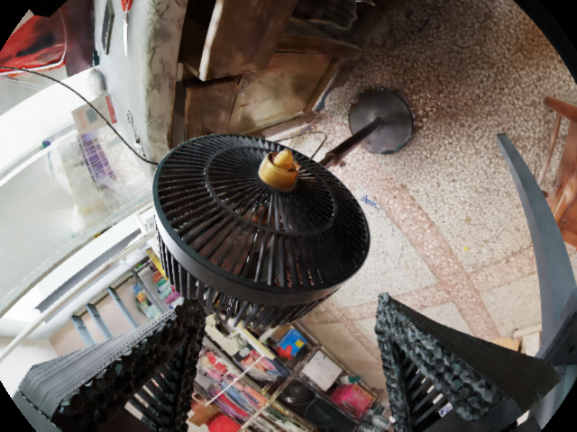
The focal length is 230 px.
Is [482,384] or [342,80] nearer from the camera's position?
[482,384]

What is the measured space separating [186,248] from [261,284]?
63mm

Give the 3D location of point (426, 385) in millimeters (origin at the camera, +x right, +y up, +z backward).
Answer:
(45, -55, -50)

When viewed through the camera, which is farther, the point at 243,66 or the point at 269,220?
the point at 243,66

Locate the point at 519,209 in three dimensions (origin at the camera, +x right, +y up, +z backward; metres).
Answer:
(0.993, 0.029, -0.623)

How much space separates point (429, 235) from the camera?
1025mm

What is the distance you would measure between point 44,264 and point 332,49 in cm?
118.0

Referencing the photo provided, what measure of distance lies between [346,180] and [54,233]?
4.428ft

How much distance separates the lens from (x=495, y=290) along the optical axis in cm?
85.1

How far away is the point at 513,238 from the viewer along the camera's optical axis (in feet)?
2.260

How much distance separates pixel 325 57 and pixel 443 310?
1.579 metres

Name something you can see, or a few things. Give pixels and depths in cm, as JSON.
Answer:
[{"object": "smartphone", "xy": [106, 31], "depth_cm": 31.2}, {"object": "red handled scissors", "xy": [125, 17], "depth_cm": 23.1}]

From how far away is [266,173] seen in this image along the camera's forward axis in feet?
0.745

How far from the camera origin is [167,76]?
32.3cm

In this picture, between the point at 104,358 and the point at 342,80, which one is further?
the point at 342,80

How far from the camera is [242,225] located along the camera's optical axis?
18.8 centimetres

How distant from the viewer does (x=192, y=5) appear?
0.401m

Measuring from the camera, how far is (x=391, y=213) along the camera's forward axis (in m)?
1.126
